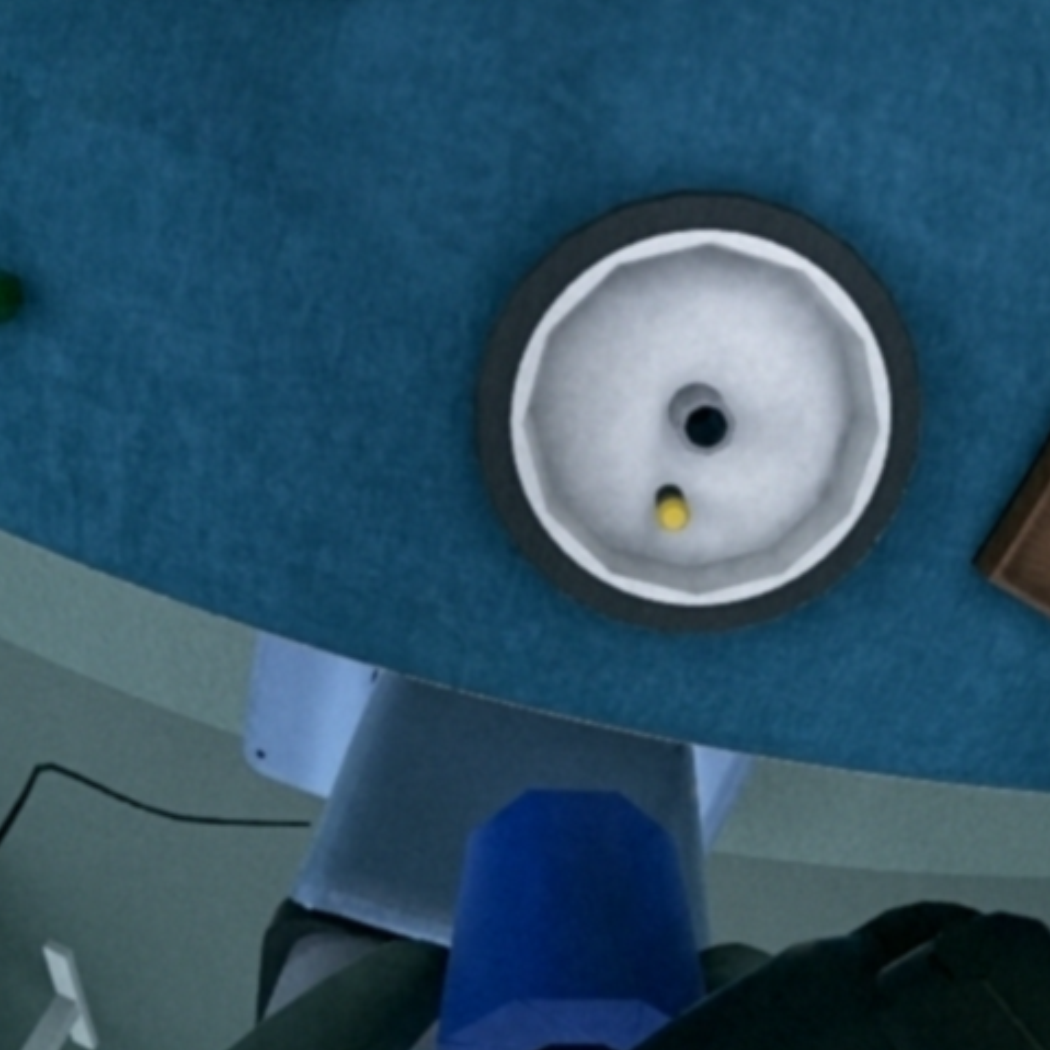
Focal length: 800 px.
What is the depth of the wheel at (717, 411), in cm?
24.6
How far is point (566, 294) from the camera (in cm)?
22.7
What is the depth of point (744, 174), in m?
0.25
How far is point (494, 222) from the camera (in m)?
0.25
